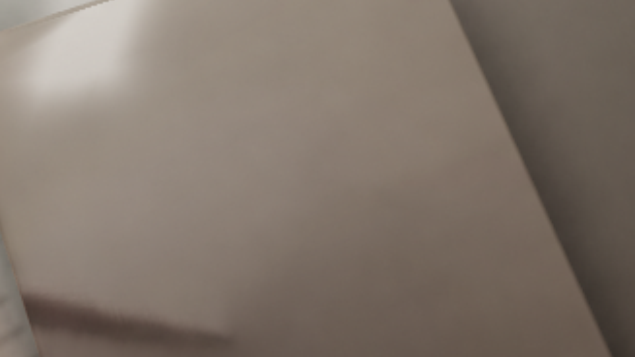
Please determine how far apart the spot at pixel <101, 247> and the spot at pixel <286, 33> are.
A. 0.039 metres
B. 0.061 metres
A
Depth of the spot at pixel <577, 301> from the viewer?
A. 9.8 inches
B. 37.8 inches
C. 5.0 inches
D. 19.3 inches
C
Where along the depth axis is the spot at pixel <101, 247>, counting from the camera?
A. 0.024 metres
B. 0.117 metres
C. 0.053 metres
B
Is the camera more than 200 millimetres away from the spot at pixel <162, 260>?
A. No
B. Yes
A
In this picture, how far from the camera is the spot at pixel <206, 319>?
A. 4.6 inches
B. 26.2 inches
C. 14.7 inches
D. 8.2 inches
A
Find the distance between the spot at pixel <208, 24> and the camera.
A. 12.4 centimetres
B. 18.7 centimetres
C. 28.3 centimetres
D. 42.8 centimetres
A
